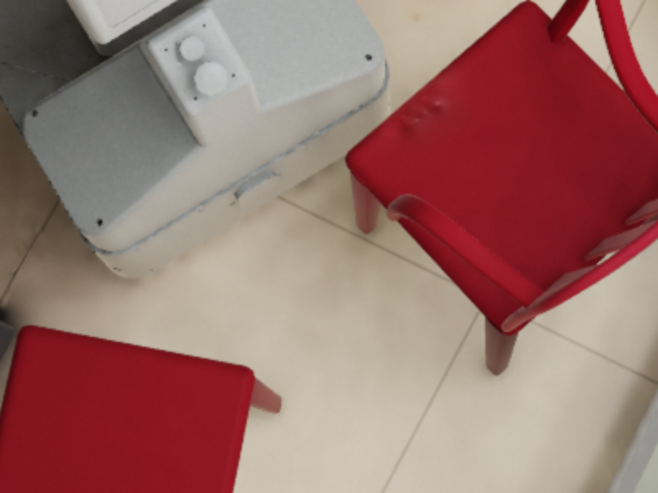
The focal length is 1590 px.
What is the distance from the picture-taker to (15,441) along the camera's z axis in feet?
6.875

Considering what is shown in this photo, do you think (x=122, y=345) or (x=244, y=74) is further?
(x=122, y=345)

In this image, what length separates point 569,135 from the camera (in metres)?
2.150

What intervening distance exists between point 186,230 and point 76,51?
0.307 meters

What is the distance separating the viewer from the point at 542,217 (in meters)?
2.130

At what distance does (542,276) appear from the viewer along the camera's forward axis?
211.4cm

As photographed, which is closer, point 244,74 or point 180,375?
point 244,74

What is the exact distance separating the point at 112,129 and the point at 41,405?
380 mm

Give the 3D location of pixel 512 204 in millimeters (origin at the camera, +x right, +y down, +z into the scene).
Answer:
(239, -55, 2135)

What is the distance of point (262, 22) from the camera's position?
2.097m

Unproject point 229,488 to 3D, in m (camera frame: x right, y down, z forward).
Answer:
(-0.129, 0.315, 2.077)

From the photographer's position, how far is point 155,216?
7.137 ft

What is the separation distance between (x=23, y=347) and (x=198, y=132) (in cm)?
40.5

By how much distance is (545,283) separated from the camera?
2112 millimetres

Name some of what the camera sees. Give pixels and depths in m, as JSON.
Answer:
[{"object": "red seat", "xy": [520, 143], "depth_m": 2.151}]

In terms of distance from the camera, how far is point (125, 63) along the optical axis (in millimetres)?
2066

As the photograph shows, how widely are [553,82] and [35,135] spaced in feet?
2.299
